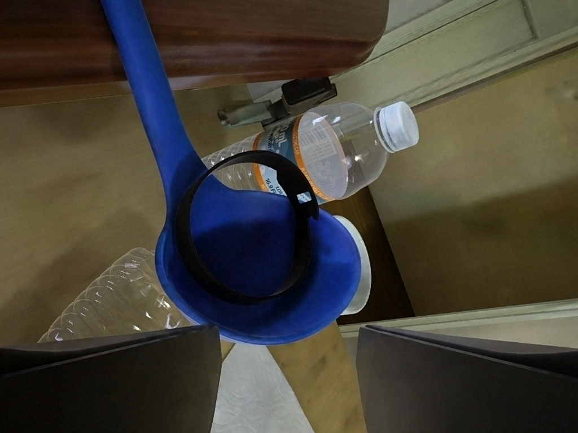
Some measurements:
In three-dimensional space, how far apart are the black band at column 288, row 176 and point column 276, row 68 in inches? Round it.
4 inches
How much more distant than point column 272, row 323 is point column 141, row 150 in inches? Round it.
7 inches
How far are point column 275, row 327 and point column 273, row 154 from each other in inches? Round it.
3 inches
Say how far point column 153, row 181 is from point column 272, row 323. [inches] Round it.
9 inches
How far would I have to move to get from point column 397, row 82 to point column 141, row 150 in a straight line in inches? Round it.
55 inches
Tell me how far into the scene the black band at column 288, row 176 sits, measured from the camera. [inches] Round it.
8 inches
